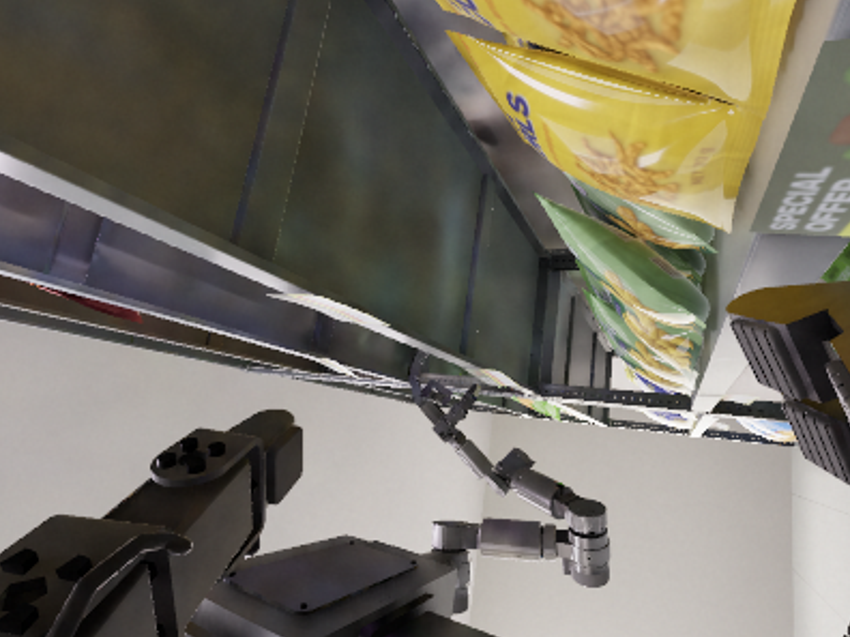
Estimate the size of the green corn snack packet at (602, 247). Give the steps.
Physical span ≈ 21.5 cm
Endpoints: (532, 191), (703, 328)
Apparent span = √((703 - 532)² + (328 - 191)²) = 219 px
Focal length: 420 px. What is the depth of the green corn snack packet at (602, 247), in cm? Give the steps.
Depth = focal length × physical span / apparent span = 420 × 21.5 / 219 = 41.2 cm
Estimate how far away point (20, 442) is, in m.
1.424
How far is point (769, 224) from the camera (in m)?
0.177
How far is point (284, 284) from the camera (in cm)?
38.7
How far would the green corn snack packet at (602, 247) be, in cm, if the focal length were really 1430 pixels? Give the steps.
Depth = focal length × physical span / apparent span = 1430 × 21.5 / 219 = 140.4 cm
